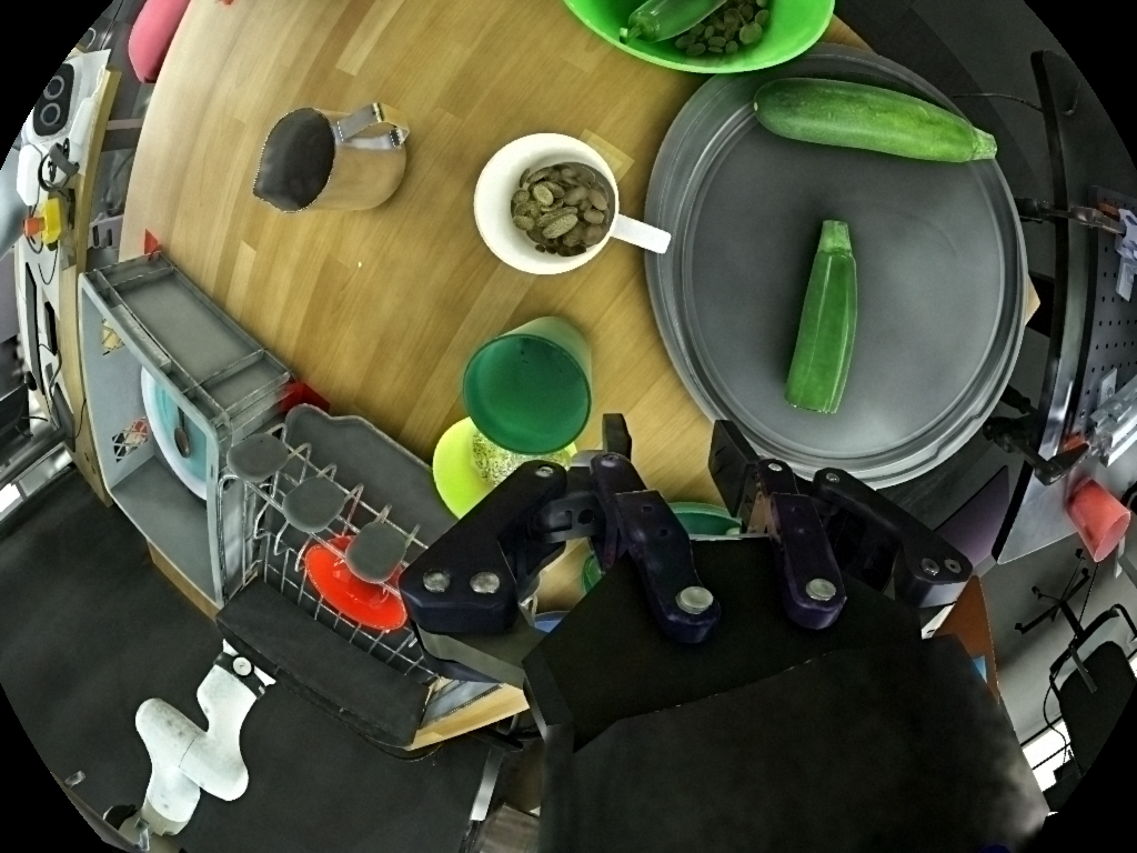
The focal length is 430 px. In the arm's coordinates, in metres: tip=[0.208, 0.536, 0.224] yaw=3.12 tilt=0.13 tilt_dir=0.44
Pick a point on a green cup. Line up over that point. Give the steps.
Green cup: pixel (523, 399)
Spot straight below the gripper: (656, 335)
Error right in the image ≈ -0.089 m
Error up in the image ≈ -0.045 m
Image right, in the arm's axes = (cos(yaw), sin(yaw)) = (cos(3.12), sin(3.12)) = (-1.000, 0.022)
Image up, in the arm's axes = (-sin(yaw), cos(yaw)) = (-0.022, -1.000)
Move = error right × image right + error up × image up = -0.089 × (-1.000, 0.022) + (-0.045) × (-0.022, -1.000) = (0.090, 0.043) m
Target = tip + move = (0.208, 0.536) + (0.090, 0.043) = (0.298, 0.579) m
Length of the move = √(0.090² + 0.043²) = 0.100 m
Lined up already (within 0.02 m)? 0.100 ≥ 0.02, so no
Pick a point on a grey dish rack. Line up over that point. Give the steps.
Grey dish rack: pixel (248, 470)
Spot straight below the gripper: (656, 335)
Error right in the image ≈ -0.280 m
Error up in the image ≈ -0.071 m
Image right, in the arm's axes = (cos(yaw), sin(yaw)) = (cos(3.12), sin(3.12)) = (-1.000, 0.022)
Image up, in the arm's axes = (-sin(yaw), cos(yaw)) = (-0.022, -1.000)
Move = error right × image right + error up × image up = -0.280 × (-1.000, 0.022) + (-0.071) × (-0.022, -1.000) = (0.282, 0.065) m
Target = tip + move = (0.208, 0.536) + (0.282, 0.065) = (0.490, 0.601) m
Length of the move = √(0.282² + 0.065²) = 0.289 m
Lined up already (within 0.02 m)? 0.289 ≥ 0.02, so no
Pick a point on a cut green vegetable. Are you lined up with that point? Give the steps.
Cut green vegetable: pixel (828, 351)
Spot straight below the gripper: (656, 335)
Error right in the image ≈ 0.113 m
Error up in the image ≈ 0.014 m (measured in the arm's xy plane; from this camera angle, the point appears below the landing spot)
Image right, in the arm's axes = (cos(yaw), sin(yaw)) = (cos(3.12), sin(3.12)) = (-1.000, 0.022)
Image up, in the arm's axes = (-sin(yaw), cos(yaw)) = (-0.022, -1.000)
Move = error right × image right + error up × image up = 0.113 × (-1.000, 0.022) + 0.014 × (-0.022, -1.000) = (-0.113, -0.012) m
Target = tip + move = (0.208, 0.536) + (-0.113, -0.012) = (0.095, 0.524) m
Length of the move = √((-0.113)² + (-0.012)²) = 0.114 m
Lined up (within 0.02 m)? 0.114 ≥ 0.02, so no
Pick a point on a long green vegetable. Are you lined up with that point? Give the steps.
Long green vegetable: pixel (776, 103)
Spot straight below the gripper: (656, 335)
Error right in the image ≈ 0.061 m
Error up in the image ≈ 0.163 m
Image right, in the arm's axes = (cos(yaw), sin(yaw)) = (cos(3.12), sin(3.12)) = (-1.000, 0.022)
Image up, in the arm's axes = (-sin(yaw), cos(yaw)) = (-0.022, -1.000)
Move = error right × image right + error up × image up = 0.061 × (-1.000, 0.022) + 0.163 × (-0.022, -1.000) = (-0.065, -0.162) m
Target = tip + move = (0.208, 0.536) + (-0.065, -0.162) = (0.143, 0.374) m
Length of the move = √((-0.065)² + (-0.162)²) = 0.175 m
Lined up (within 0.02 m)? 0.175 ≥ 0.02, so no
